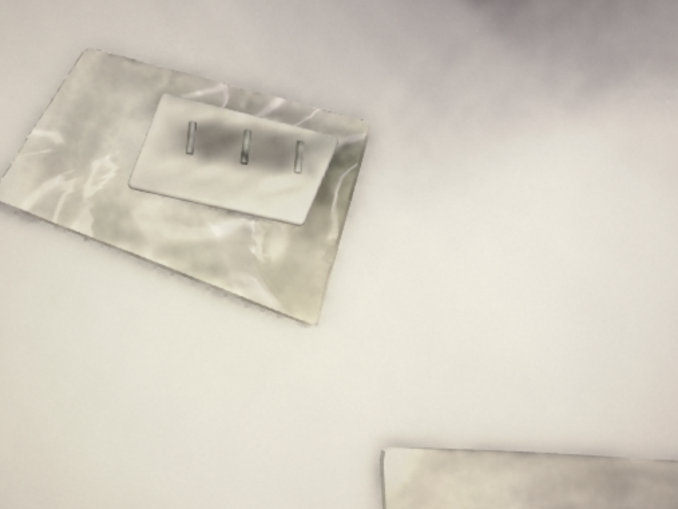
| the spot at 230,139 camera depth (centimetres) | 48.1 |
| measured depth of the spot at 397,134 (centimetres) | 49.0 |
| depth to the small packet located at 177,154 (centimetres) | 47.9 |
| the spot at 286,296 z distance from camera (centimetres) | 46.9 |
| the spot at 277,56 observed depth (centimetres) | 49.8 |
